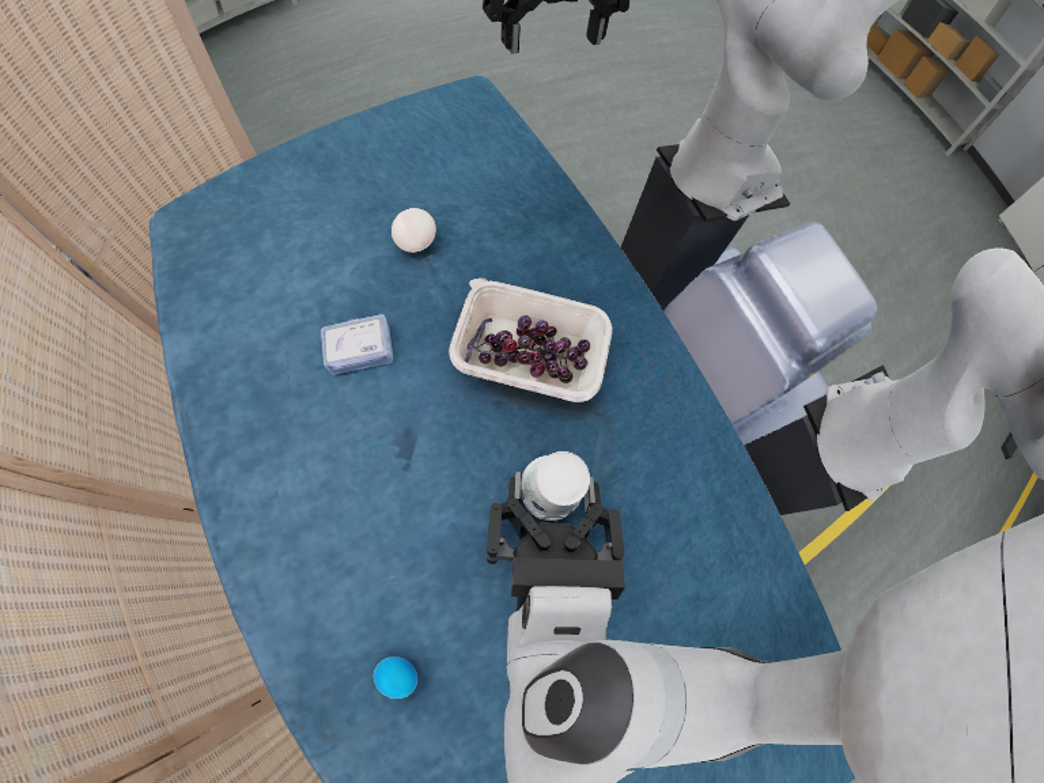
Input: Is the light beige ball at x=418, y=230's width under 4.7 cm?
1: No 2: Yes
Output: 1
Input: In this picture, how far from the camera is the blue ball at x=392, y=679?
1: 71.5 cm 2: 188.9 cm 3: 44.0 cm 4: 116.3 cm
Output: 3
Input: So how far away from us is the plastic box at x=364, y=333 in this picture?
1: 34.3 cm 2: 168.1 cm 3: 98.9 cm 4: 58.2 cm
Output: 4
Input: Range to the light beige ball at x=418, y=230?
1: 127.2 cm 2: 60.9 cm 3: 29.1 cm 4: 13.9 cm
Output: 2
